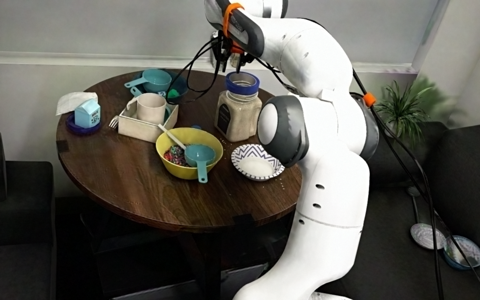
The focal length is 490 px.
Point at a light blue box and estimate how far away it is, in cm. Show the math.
Pixel: (83, 112)
Edges: (74, 113), (100, 113)
Span in the image = 100 - 74 = 26 px
Actual span ≈ 6.9 cm
Distance = focal length · actual span / span in the image = 490 · 6.9 / 26 = 130.0 cm
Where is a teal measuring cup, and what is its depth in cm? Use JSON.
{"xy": [152, 80], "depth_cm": 158.5}
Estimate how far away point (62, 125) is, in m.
1.38
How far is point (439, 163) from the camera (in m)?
2.45
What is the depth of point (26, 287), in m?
1.76
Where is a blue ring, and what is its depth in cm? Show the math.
Pixel: (240, 76)
Edges: (225, 80), (259, 86)
Span in the image = √((259 - 225)² + (86 - 80)²) = 35 px
Actual span ≈ 9.7 cm
Distance = focal length · actual span / span in the image = 490 · 9.7 / 35 = 135.8 cm
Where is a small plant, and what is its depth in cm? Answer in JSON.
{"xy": [399, 127], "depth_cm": 229.9}
